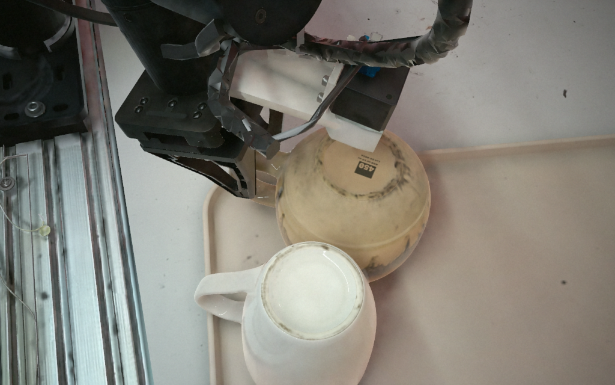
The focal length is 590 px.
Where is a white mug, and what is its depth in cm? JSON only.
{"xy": [288, 319], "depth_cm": 29.8}
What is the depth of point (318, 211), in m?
0.352
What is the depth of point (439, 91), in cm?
51.1
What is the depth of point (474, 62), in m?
0.528
